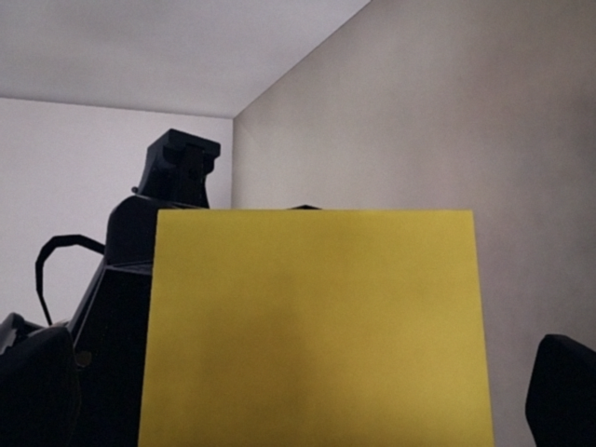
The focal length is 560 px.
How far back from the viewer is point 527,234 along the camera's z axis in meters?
0.286

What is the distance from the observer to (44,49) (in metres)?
0.596

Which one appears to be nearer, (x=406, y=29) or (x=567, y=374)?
(x=567, y=374)

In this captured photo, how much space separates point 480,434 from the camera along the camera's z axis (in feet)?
0.307

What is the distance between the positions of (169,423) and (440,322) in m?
0.050

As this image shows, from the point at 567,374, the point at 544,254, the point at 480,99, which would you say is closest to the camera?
the point at 567,374

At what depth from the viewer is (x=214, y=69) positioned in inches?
25.73

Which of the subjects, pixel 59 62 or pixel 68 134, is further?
pixel 68 134

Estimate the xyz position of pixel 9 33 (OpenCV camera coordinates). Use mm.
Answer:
(-284, -187, 548)

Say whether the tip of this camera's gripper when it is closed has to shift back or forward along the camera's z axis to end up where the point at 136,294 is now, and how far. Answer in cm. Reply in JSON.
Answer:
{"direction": "forward", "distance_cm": 5.6}

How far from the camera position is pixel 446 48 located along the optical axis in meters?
0.358

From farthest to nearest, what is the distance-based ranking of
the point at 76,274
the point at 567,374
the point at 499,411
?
the point at 76,274
the point at 499,411
the point at 567,374

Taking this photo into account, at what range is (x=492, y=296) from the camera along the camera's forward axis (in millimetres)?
310

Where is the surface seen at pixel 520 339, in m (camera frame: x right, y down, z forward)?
(0.115, 0.060, 0.289)

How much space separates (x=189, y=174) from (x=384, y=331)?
11.5 centimetres

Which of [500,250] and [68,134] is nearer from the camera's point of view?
[500,250]

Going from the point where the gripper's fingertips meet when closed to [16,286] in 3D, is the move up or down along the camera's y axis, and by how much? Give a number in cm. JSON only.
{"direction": "down", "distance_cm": 5.9}

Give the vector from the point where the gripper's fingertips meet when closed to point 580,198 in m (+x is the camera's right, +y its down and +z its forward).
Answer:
(0.128, -0.043, 0.132)

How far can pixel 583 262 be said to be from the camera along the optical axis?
9.96 inches

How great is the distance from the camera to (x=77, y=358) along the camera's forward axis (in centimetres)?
15.3

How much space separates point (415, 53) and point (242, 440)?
349mm

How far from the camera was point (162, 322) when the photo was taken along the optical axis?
3.95 inches

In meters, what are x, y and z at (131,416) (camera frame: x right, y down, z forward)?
(-0.051, 0.059, 0.171)

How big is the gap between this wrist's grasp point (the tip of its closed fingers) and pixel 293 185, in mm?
508

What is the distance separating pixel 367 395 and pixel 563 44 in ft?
0.777

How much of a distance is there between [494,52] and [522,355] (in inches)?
6.55

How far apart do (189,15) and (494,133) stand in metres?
0.309
